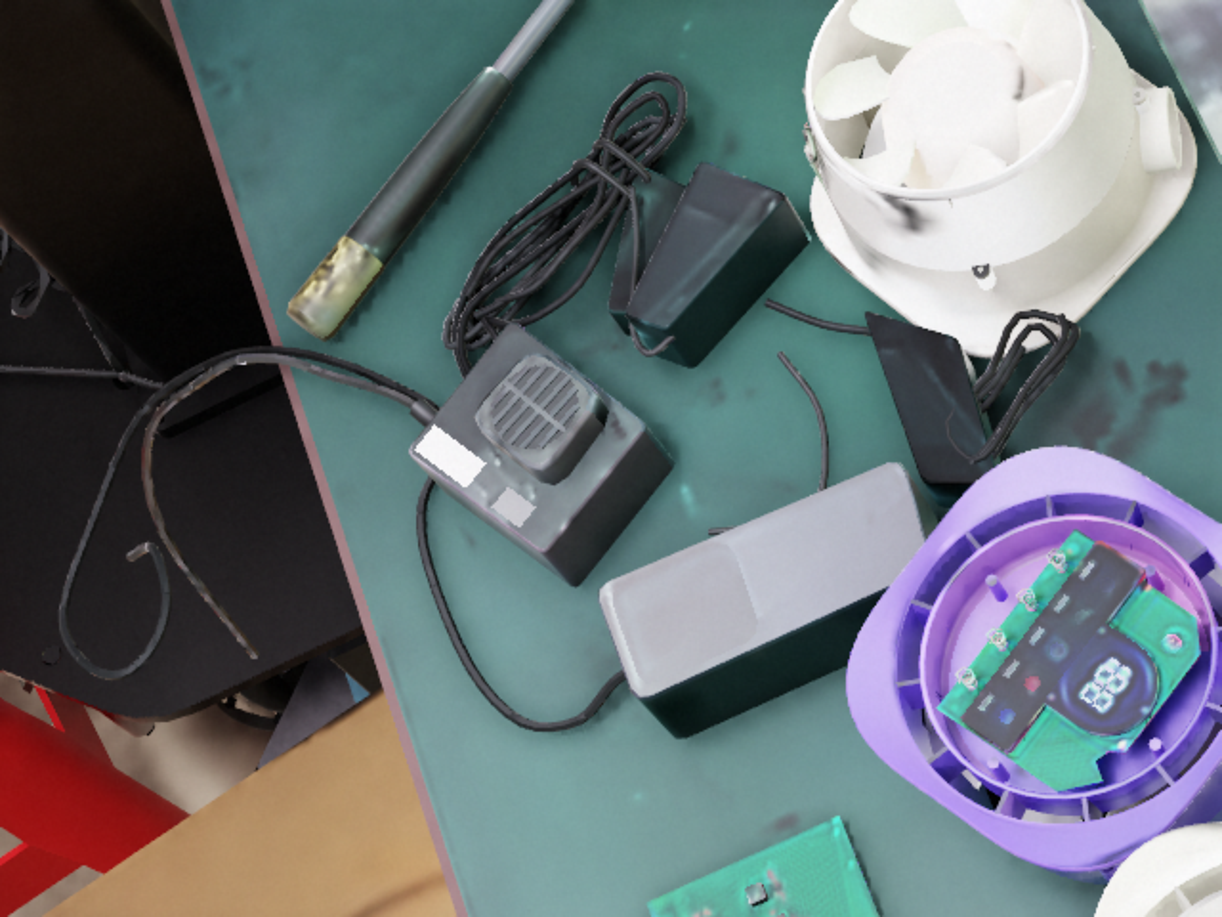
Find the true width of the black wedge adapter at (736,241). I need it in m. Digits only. 0.08
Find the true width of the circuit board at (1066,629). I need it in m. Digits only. 0.07
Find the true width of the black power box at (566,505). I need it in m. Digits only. 0.09
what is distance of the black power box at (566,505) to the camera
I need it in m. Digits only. 1.40
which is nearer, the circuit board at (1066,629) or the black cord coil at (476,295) circuit board
